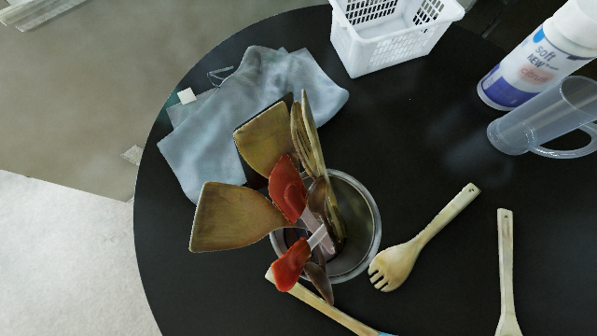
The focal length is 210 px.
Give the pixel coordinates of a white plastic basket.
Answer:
(366,49)

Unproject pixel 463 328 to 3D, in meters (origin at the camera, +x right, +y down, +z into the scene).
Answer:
(0.285, 0.277, 0.366)

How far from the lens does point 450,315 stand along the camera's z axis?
0.372 m

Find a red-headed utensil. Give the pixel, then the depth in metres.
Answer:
(288, 189), 0.246 metres

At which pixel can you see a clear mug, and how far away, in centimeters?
[514,131], 44.2 centimeters

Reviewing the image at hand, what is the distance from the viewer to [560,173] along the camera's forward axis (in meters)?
0.469

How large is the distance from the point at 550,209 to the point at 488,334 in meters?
0.293

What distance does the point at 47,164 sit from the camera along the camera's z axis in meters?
0.720

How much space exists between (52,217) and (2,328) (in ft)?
1.671

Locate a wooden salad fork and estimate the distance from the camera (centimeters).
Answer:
(389, 268), 38.7 centimeters

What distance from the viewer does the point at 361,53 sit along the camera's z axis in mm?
486

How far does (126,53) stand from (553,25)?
3.533 ft

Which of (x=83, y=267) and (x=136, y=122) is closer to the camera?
(x=136, y=122)

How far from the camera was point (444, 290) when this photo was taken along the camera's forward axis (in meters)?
0.386

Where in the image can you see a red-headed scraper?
[286,277]

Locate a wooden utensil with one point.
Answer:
[232,216]

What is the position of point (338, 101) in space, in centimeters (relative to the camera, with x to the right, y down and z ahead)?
(9.6, -16.1, 50.9)

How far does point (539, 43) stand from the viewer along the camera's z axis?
1.325ft

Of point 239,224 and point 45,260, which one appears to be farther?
point 45,260

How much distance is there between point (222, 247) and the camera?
0.192 meters

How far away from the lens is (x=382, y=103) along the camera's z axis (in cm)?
53.2

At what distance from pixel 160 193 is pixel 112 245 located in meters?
1.025

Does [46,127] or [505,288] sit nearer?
[505,288]
